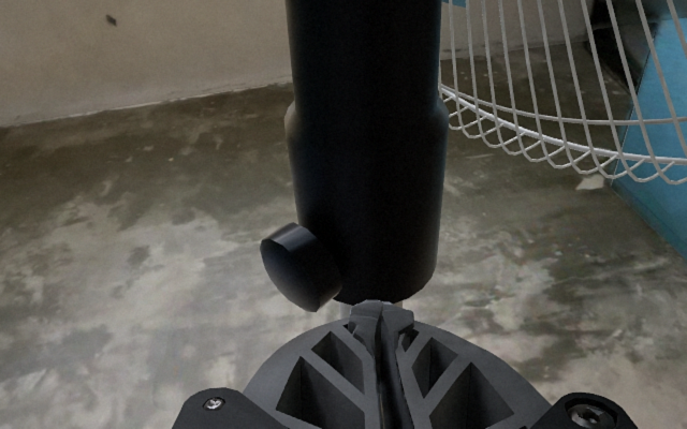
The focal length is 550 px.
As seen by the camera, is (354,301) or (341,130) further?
(354,301)

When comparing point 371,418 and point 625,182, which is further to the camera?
point 625,182

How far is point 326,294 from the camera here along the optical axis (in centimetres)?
17.6

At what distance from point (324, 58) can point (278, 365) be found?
83 mm

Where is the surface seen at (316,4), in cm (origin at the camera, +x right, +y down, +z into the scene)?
(-0.7, -5.1, 13.3)

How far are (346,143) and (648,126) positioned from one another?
53.57 inches

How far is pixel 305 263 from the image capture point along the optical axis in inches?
6.68

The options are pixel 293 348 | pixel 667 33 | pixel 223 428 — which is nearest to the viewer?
pixel 223 428

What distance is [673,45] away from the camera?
1.559 m

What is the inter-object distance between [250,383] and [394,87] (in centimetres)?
9.0

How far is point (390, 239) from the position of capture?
0.174 meters

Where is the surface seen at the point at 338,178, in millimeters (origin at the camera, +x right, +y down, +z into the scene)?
(-1, -10, 159)

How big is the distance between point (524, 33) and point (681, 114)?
1.365m

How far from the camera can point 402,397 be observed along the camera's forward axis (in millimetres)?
79

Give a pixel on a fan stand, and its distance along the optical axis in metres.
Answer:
[346,181], 0.159 metres

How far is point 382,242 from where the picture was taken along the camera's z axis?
175 mm

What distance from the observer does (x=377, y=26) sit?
13.3 centimetres

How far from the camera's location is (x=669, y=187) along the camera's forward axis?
113.9cm
